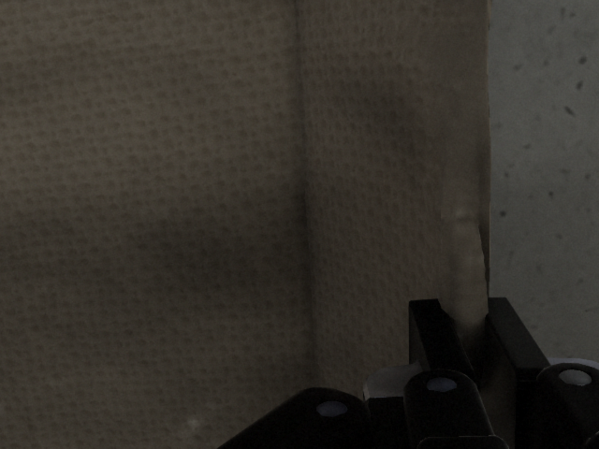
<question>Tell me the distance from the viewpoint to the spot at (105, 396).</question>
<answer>27.5 centimeters.</answer>
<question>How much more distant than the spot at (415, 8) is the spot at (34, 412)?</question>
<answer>10.2 centimeters.</answer>
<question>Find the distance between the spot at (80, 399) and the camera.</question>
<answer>27.7 centimeters.</answer>
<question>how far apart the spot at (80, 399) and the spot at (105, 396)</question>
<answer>1.0 centimeters.</answer>
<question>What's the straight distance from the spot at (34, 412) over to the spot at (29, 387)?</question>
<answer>1.0 centimeters.</answer>
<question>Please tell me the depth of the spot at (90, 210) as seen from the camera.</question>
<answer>25.6 centimeters.</answer>
